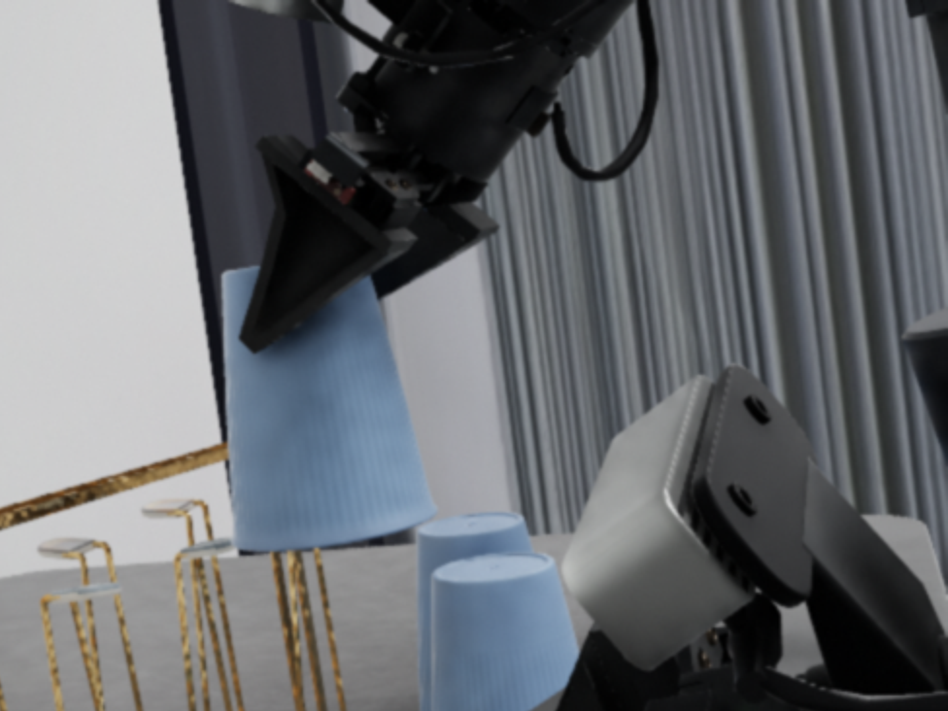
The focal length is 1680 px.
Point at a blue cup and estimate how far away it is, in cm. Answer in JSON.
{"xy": [304, 492], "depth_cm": 63.7}
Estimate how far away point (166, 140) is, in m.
2.05
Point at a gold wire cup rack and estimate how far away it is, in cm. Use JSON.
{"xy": [166, 509], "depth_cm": 83.2}
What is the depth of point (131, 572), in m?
1.44
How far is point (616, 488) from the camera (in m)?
0.28
